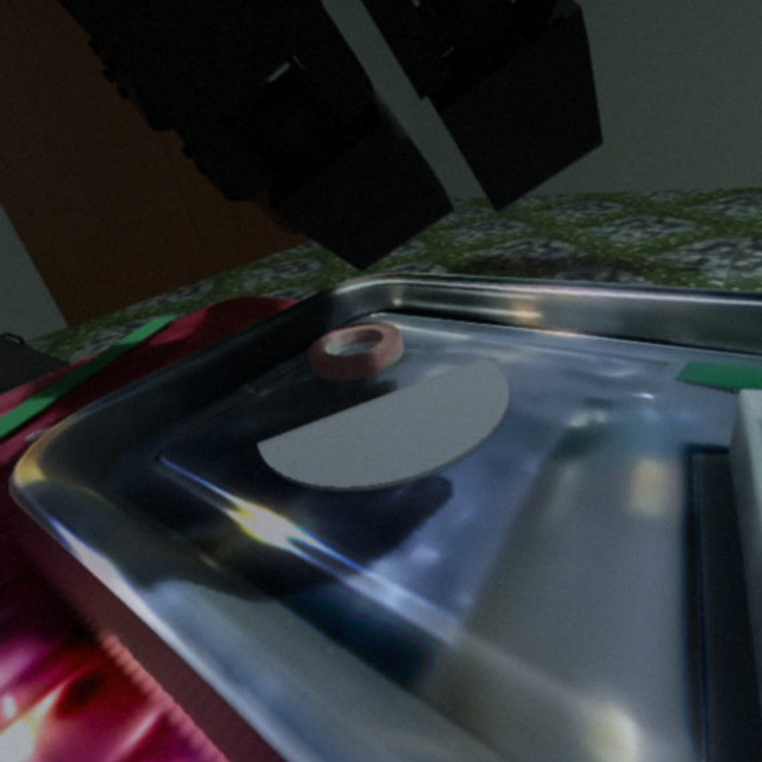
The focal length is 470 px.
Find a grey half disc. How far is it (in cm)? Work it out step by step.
Location: (376, 437)
Edges: (286, 480), (510, 395)
Size in the image = sqrt((510 - 286)**2 + (480 - 395)**2) = 240 px
Real size ~ 8.4 cm
Distance from the camera = focal length * real size / size in the image = 470 * 8.4 / 240 = 16.4 cm
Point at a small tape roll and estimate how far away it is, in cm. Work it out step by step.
Location: (340, 368)
Edges: (310, 362), (401, 340)
Size in the image = sqrt((401 - 310)**2 + (362 - 340)**2) = 94 px
Real size ~ 4.3 cm
Distance from the camera = focal length * real size / size in the image = 470 * 4.3 / 94 = 21.5 cm
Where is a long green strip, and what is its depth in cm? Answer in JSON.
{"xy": [81, 374], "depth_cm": 26.6}
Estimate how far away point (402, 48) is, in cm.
6.1
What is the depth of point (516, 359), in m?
0.204
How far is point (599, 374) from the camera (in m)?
0.183
